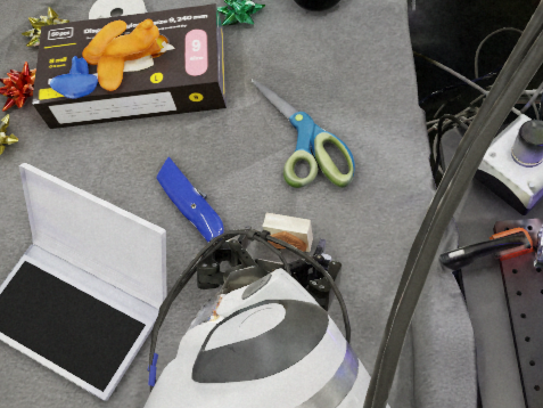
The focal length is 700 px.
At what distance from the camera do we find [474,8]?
187.4 cm

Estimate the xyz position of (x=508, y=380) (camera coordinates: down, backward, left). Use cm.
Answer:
(18.3, -72.4, -24.7)

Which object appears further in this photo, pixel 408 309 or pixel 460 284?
pixel 460 284

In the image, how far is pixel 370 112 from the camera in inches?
35.31

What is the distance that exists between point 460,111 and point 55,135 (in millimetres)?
1104

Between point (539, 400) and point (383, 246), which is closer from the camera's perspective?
point (539, 400)

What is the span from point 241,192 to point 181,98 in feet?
0.49

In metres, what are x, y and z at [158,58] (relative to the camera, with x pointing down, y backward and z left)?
(-0.186, -0.901, 0.144)

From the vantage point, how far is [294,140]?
891 mm

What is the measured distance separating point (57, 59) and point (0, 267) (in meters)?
0.28

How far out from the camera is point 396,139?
2.870 feet

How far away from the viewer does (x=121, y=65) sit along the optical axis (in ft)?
2.94

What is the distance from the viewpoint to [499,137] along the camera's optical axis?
803 mm

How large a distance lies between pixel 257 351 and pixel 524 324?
0.37m

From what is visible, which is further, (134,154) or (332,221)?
(134,154)

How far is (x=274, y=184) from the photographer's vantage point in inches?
34.05

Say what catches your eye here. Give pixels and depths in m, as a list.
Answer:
- orange glove [105, 49]: 0.906 m
- black glove box [187, 50]: 0.904 m

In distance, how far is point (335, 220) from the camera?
832 mm
